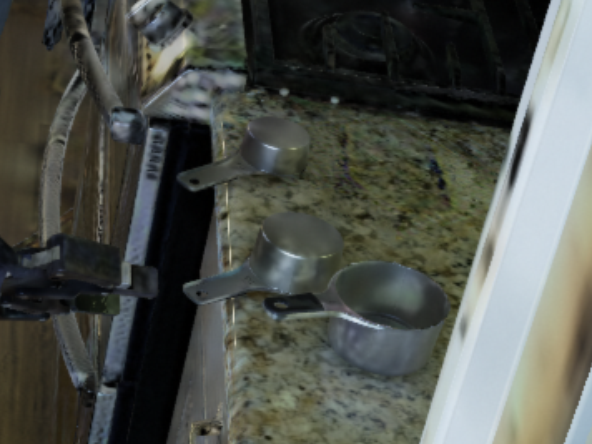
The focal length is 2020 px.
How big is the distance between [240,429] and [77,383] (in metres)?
0.64

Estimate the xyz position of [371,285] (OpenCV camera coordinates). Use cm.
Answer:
(5.7, 4.7, 151.2)

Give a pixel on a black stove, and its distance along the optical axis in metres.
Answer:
[386,92], 1.797 metres

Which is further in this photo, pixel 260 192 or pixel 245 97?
pixel 245 97

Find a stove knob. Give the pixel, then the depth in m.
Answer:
(162, 22), 1.828 m

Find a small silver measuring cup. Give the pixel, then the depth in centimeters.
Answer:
[286,150], 165.5 centimeters

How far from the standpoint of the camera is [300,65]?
1800 millimetres

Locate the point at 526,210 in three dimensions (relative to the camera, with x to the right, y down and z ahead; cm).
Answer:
(9.7, -0.5, 84.9)

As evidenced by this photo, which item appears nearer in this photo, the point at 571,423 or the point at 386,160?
the point at 571,423

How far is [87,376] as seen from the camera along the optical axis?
199.6 centimetres

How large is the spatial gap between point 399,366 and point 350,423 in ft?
0.23

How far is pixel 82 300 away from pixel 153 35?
0.44 metres

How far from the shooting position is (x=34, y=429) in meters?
2.76

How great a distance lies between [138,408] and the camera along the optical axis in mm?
1970

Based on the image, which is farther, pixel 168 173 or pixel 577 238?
pixel 168 173

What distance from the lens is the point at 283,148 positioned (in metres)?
1.65

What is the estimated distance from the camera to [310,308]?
1.43 metres

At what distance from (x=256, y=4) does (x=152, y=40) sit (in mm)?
108

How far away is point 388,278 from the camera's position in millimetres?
1511

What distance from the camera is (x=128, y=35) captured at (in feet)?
7.05
